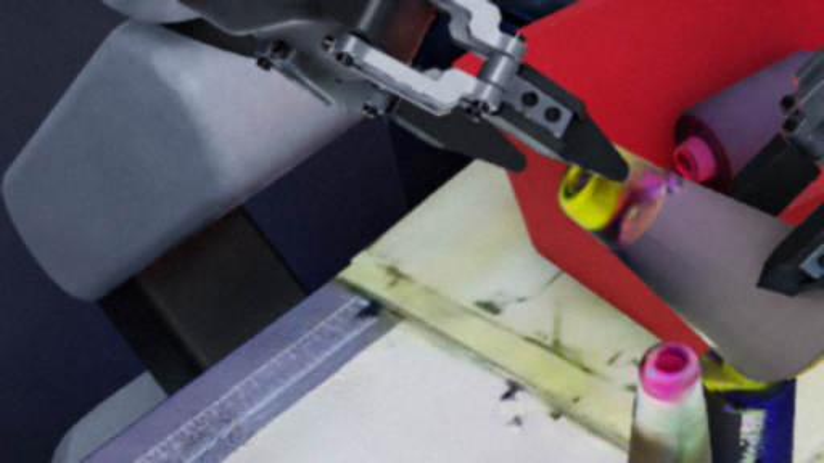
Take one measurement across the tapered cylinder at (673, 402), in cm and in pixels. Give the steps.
Real size ≈ 3.1 cm
Opposite edges: (634, 402), (704, 402)
Size in pixels = 704 − 634 = 70 px
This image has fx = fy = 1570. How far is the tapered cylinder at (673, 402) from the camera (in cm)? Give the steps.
Distance = focal length × real size / size in pixels = 1570 × 3.1 / 70 = 69.5 cm
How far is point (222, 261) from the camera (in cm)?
135.9
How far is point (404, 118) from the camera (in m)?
0.589
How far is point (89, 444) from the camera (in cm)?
151.9
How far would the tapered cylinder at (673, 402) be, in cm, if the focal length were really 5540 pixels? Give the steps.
Distance = focal length × real size / size in pixels = 5540 × 3.1 / 70 = 245.3 cm
